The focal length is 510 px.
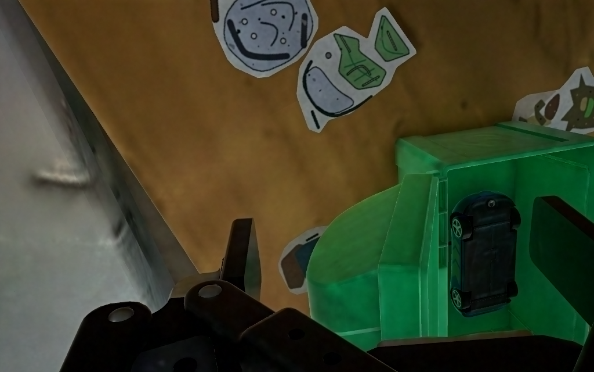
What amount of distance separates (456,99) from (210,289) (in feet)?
0.633

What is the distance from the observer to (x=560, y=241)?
14.0cm

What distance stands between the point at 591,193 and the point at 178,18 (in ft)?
0.652

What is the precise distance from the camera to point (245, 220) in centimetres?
15.0

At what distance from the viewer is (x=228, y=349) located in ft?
0.323

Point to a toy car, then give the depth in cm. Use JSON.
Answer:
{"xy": [480, 227], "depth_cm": 25.7}

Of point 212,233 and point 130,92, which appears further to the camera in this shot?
point 212,233

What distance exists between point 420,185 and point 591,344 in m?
0.110

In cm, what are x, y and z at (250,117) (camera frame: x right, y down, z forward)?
(-2.2, -3.3, 24.5)

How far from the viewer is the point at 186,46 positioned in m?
0.229

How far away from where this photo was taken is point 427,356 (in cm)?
9.1

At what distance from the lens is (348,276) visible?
148 millimetres

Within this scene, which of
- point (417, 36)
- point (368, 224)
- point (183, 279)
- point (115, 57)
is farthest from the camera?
point (417, 36)

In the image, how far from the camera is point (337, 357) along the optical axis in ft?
0.270

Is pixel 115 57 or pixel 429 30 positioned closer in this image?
pixel 115 57

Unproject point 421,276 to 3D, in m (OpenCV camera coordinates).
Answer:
(0.033, 0.024, 0.136)

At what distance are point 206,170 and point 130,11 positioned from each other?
3.09 inches

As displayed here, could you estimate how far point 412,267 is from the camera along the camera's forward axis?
13.5 cm
